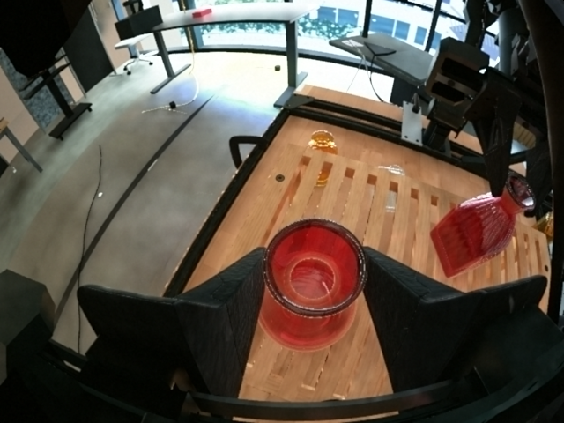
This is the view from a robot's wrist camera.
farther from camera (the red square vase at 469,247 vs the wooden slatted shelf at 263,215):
The wooden slatted shelf
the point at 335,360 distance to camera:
16.1 cm
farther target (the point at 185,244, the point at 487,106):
The point at 185,244
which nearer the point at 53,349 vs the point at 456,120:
The point at 53,349
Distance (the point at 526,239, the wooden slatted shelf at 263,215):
34.2 cm
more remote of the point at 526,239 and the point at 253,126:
The point at 253,126
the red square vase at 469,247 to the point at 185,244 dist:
128.1 cm
